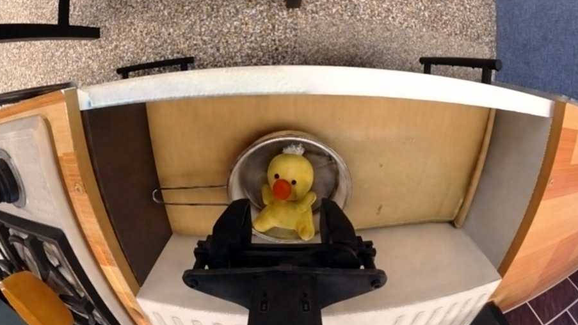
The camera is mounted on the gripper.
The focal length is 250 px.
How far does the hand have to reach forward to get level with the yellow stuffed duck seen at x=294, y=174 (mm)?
23

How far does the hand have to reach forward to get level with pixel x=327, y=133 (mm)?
53

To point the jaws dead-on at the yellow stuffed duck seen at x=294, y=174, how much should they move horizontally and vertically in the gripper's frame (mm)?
right: 6, up: 18

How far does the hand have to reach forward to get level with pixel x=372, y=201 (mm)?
58

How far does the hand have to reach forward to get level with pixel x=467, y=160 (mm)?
53

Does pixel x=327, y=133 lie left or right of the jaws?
right

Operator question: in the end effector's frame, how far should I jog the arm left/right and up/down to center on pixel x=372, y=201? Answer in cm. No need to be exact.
right: 8, down: 3

